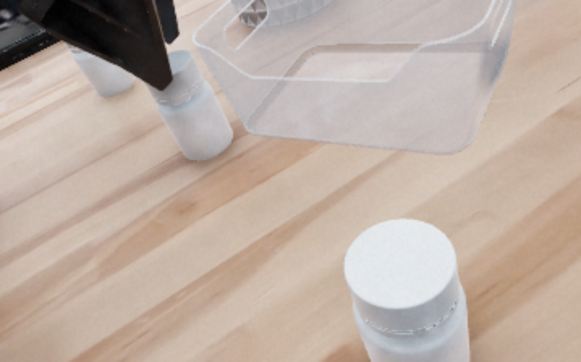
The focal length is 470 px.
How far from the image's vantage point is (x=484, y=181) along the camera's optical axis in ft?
0.870

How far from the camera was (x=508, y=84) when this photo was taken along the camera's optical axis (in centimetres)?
32.2

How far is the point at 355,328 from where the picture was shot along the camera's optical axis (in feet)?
0.729

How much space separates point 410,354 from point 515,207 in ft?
0.409

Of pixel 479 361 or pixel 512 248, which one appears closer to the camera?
pixel 479 361

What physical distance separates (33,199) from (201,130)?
0.166 meters

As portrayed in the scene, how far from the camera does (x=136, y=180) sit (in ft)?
1.222

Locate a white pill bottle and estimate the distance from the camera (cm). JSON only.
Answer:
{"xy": [190, 122], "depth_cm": 34.0}

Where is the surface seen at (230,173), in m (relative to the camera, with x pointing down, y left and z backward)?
(-0.003, 0.043, -0.342)

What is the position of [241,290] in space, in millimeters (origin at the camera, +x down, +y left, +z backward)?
(63, 27, -261)

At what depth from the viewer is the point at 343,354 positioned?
0.214 m

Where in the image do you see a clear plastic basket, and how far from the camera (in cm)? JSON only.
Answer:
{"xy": [410, 47], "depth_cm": 38.7}

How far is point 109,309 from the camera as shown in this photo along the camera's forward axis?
28.1cm

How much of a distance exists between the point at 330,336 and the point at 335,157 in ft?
0.439

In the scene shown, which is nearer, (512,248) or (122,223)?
(512,248)

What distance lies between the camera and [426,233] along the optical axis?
16.2 cm

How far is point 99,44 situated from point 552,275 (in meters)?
0.270

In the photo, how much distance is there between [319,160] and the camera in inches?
12.72
